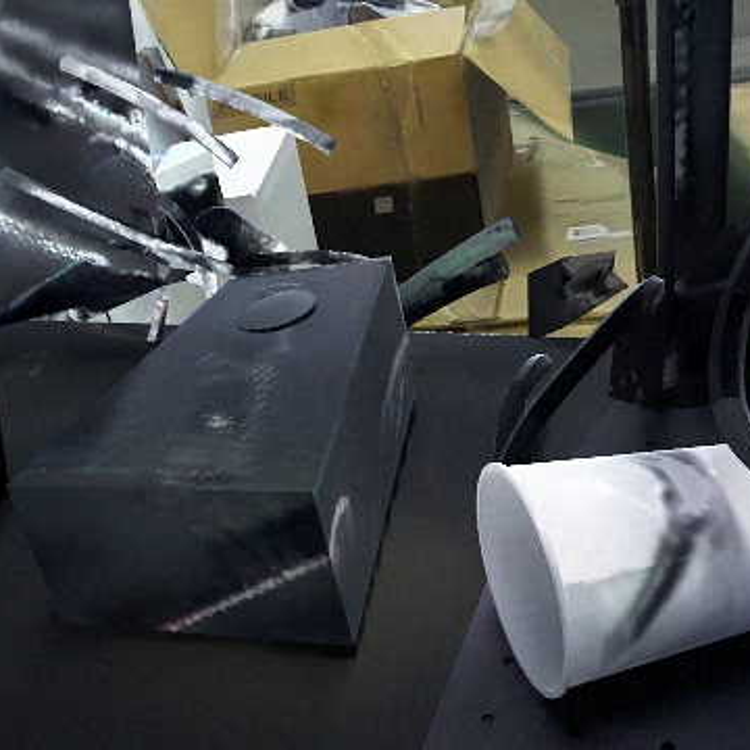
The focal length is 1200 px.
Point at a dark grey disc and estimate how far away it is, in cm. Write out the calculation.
Position in the image: (282, 313)
Opposite edges: (237, 325), (316, 299)
Apparent size = √((316 - 237)² + (325 - 299)²) = 83 px
Real size ≈ 3.9 cm
Depth = focal length × real size / apparent size = 1200 × 3.9 / 83 = 56.4 cm
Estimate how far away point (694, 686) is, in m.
0.42
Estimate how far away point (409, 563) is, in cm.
51.4
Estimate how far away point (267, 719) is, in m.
0.45
